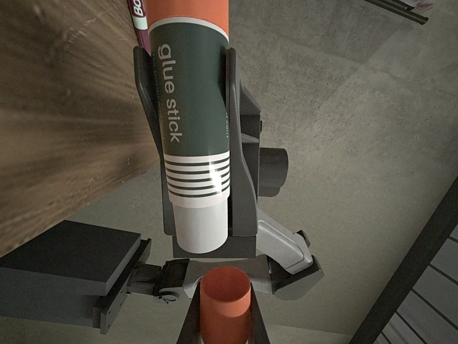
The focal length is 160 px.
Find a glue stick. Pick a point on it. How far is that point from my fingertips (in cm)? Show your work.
Where the fingertips would meet: at (226, 287), depth ≈ 9.8 cm
Glue stick: at (184, 39), depth ≈ 4.5 cm
Ahead = object depth − fingertip depth = 4.5 − 9.8 = -5.3 cm
Right of the fingertips ≈ -1.1 cm
Down from the fingertips ≈ -10.7 cm
Straight-line distance = √(ahead² + right² + down²) = √((-5.3)² + (-1.1)² + (-10.7)²) = 12.0 cm
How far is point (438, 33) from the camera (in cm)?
72.6
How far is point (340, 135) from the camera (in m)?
0.833
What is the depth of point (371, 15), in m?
0.698
